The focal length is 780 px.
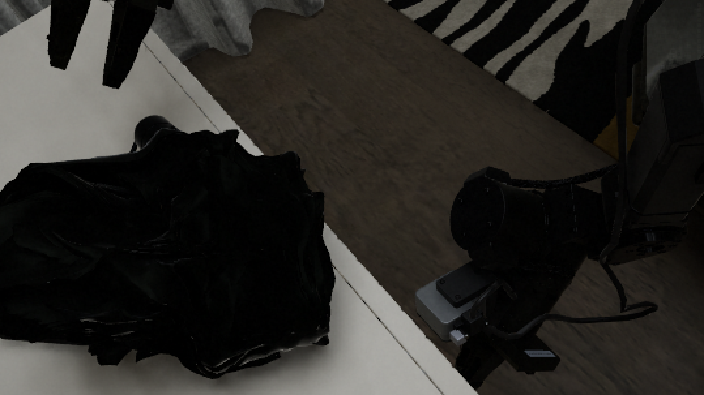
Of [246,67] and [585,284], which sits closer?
[585,284]

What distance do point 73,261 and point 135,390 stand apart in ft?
0.405

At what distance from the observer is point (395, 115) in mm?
1275

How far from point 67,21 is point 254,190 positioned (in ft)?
0.801

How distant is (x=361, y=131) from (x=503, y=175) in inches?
27.23

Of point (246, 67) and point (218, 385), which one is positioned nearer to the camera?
point (218, 385)

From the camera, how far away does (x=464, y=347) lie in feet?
2.208

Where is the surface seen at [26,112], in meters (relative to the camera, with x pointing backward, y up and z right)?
(-0.806, 0.087, -0.335)

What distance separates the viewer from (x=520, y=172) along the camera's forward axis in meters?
1.120

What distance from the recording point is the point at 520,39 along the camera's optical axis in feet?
4.223

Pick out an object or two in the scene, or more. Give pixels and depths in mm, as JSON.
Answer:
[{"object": "white cabinet", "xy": [432, 365], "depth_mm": 484}]

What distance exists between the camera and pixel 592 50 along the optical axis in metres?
1.222

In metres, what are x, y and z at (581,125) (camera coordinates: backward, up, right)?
(-1.130, 0.104, 0.335)

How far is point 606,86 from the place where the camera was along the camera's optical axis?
3.819 feet

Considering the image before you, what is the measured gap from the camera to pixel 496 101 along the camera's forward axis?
1226mm

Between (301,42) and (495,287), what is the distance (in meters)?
0.999

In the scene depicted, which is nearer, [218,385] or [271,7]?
[218,385]

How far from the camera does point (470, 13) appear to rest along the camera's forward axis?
1368 mm
